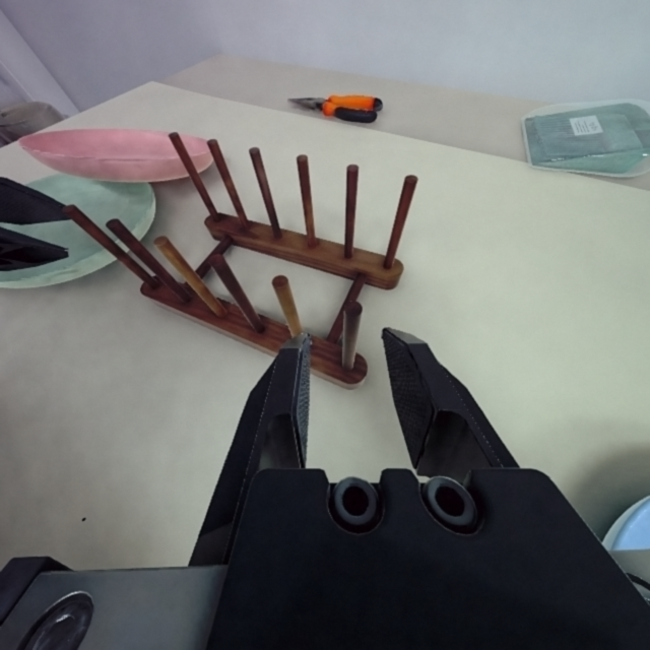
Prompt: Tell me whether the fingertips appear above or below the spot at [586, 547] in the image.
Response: above

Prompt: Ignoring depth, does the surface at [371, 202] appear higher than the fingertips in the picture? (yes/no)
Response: yes

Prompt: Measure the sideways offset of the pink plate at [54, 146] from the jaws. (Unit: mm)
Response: left 336

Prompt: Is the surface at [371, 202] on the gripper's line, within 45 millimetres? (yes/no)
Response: no

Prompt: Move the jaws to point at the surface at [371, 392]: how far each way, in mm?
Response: right 25; down 73

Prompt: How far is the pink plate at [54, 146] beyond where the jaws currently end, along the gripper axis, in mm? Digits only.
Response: 251

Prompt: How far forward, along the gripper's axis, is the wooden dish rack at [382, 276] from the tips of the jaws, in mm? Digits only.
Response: 114

